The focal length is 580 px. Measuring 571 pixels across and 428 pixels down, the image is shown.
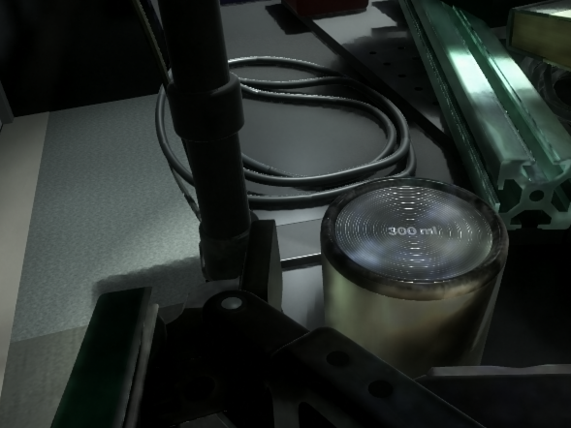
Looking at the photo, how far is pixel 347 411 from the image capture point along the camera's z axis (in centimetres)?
8.2

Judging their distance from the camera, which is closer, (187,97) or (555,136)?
(187,97)

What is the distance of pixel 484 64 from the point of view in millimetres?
371

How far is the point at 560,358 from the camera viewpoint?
234 mm

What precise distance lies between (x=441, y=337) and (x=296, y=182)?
0.525ft

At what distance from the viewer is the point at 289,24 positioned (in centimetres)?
57.1

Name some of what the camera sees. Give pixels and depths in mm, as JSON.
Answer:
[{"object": "cable coil", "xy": [406, 146], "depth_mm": 349}]

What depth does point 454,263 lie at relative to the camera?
181 millimetres

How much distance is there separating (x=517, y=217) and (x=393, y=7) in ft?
1.136

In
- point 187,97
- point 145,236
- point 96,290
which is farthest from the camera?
point 145,236

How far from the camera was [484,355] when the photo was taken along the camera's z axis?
23.7 centimetres

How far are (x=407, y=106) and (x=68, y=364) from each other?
1349 millimetres

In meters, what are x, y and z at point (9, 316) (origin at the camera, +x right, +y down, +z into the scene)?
(-0.774, 0.286, 1.652)

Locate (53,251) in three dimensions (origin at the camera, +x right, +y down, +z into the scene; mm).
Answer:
(-742, 119, 1881)

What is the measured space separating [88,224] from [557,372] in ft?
6.628

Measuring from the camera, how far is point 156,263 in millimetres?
1792

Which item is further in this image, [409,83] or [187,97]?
[409,83]

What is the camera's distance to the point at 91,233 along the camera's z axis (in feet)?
6.369
